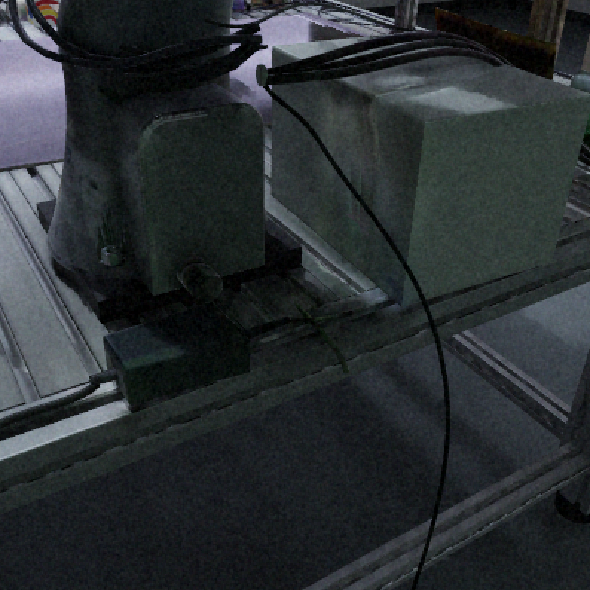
Operator: depth from camera for the power supply brick at (147, 352)
Measure in mm. Leave out the unit.
Robot: 457
Operator: depth from camera for the spot at pixel (202, 366)
Measure in mm. Leave out the unit.
Robot: 468
Operator: depth from camera for the spot at pixel (122, 474)
Measure in mm. Leave out the unit.
Robot: 1380
Operator: depth from camera for the spot at pixel (399, 130)
Measure in mm. Leave out the unit.
Robot: 505
